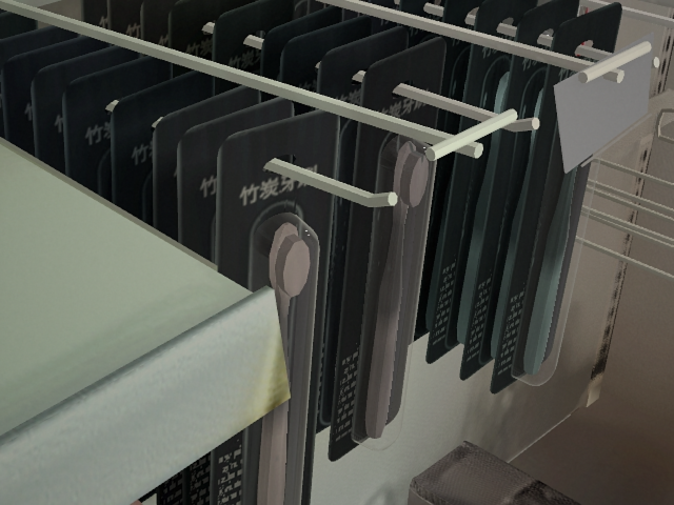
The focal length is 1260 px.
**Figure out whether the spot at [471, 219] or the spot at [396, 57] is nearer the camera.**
spot at [396, 57]

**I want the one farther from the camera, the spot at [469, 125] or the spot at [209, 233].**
spot at [469, 125]

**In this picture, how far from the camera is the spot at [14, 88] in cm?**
52.3

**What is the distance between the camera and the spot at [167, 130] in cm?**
46.6

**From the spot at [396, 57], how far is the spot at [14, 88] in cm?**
15.9

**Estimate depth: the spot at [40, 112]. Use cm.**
51.3

